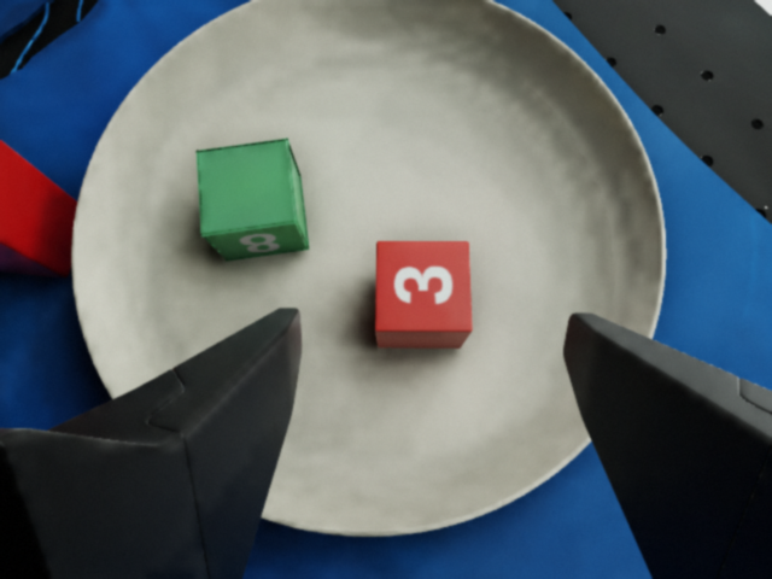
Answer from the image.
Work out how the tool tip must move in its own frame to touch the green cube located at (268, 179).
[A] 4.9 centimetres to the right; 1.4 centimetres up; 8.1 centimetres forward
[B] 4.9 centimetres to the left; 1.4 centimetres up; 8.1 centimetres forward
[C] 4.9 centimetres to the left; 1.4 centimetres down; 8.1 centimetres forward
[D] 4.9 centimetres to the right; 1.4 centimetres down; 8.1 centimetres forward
[B]

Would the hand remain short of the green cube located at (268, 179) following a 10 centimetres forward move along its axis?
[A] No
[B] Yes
[A]

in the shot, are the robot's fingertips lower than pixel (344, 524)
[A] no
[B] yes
[A]

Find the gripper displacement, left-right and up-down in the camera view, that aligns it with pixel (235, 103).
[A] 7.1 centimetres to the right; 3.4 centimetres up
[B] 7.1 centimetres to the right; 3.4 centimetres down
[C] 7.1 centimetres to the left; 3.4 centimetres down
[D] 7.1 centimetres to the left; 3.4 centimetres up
[D]

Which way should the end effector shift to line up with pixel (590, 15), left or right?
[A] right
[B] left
[A]

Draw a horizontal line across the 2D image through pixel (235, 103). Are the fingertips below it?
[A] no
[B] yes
[B]

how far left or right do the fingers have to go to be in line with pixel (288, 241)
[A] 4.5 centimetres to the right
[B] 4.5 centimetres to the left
[B]

